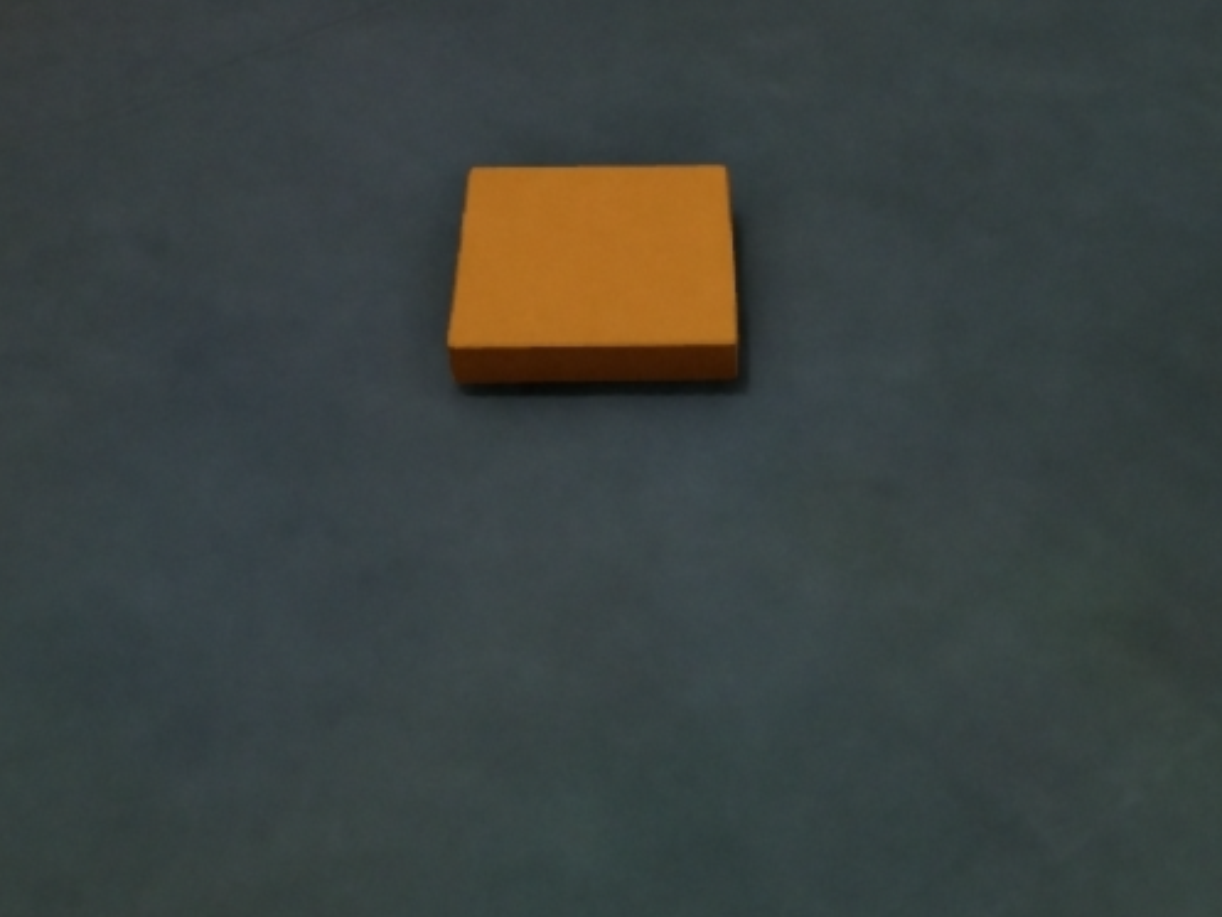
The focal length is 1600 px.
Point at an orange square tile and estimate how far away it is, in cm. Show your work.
Location: (534, 237)
Edges: (455, 275), (734, 272)
Apparent size = √((734 - 455)² + (275 - 272)²) = 279 px
Physical size ≈ 2.6 cm
Distance = focal length × physical size / apparent size = 1600 × 2.6 / 279 = 14.9 cm
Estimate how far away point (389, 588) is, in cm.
13.1
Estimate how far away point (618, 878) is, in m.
0.114
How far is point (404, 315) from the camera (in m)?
0.155
